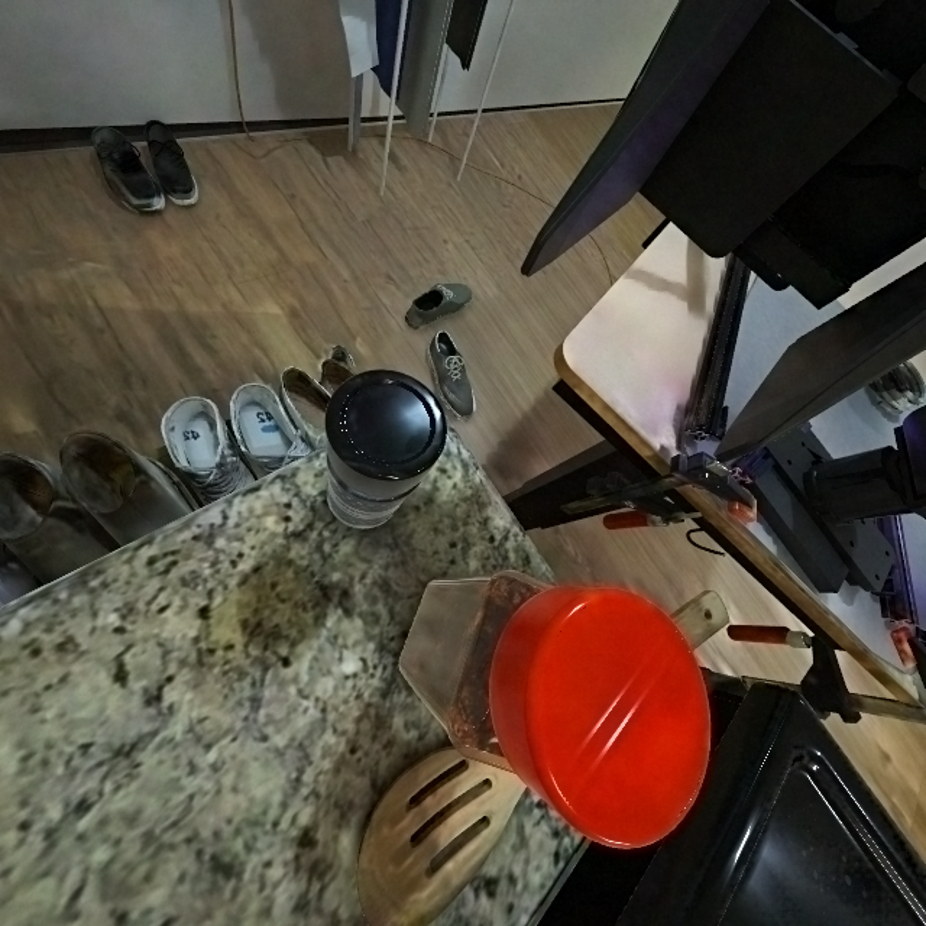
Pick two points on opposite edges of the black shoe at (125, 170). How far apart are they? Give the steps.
Physical size: about 11.7 cm
Opposite edges: (107, 181), (141, 161)
Size in the image = sqrt((141 - 107)^2 + (181 - 161)^2) = 39 px
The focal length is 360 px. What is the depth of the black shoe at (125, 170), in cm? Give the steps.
Distance from the camera = focal length * physical size / size in the image = 360 * 11.7 / 39 = 108.0 cm
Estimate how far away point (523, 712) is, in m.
0.084
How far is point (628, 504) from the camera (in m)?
0.439
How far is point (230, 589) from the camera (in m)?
0.193
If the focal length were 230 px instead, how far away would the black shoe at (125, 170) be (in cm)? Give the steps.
Distance from the camera = focal length * physical size / size in the image = 230 * 11.7 / 39 = 69.0 cm
